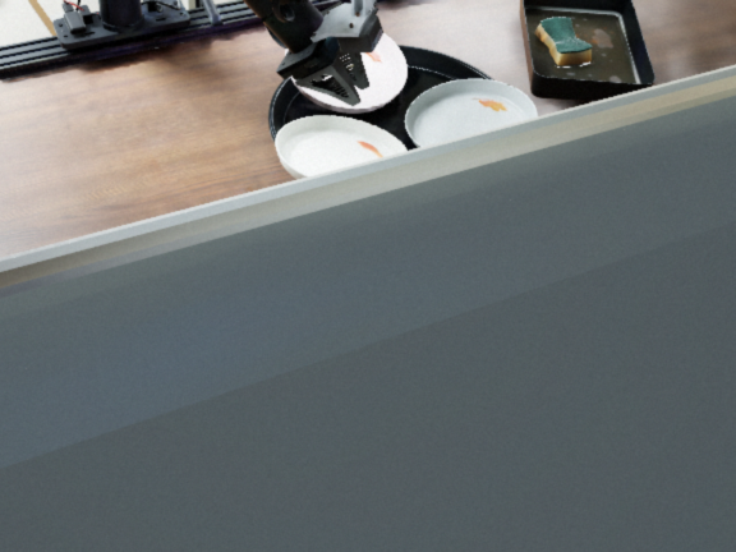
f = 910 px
What's the depth to the spot at (578,46) (meters)? Number only.
1.43
How far does the camera sit from the spot at (334,51) (meters)? Number only.
1.07
In this picture, how far from the camera is the spot at (382,64) (meters)? Number only.
1.39
